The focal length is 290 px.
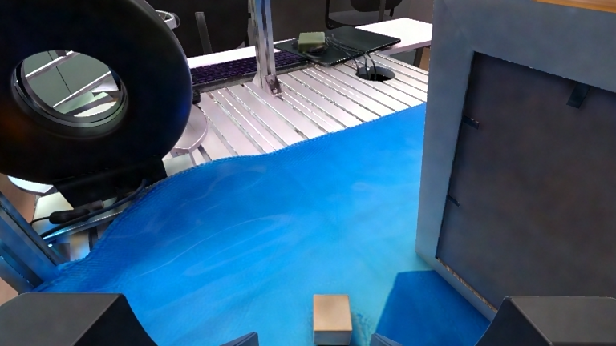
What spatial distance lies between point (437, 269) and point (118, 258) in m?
0.329

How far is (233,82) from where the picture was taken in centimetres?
72.1

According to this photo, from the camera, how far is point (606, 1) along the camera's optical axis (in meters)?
0.092

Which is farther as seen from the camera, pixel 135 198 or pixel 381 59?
pixel 381 59

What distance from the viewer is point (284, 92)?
0.644 meters

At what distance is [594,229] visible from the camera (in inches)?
5.25

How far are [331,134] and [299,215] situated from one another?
0.198 meters

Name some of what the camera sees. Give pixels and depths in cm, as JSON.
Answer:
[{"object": "small wooden cube", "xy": [326, 326], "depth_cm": 23.0}, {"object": "olive-green block", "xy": [311, 42], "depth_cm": 79.6}]

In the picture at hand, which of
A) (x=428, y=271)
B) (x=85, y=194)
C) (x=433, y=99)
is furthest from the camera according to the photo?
(x=85, y=194)

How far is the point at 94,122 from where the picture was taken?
1.205ft

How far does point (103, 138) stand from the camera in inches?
13.43

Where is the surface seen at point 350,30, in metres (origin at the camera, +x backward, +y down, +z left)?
(-1.004, -0.491, -0.144)

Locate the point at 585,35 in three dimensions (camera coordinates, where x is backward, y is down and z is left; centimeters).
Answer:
(-9.7, -4.5, -9.1)

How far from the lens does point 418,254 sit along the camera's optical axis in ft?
1.032

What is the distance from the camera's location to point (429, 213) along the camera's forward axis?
24.7 cm

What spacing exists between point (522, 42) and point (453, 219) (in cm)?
14.4

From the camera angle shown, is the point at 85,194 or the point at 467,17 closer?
the point at 467,17

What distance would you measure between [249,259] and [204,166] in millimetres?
160
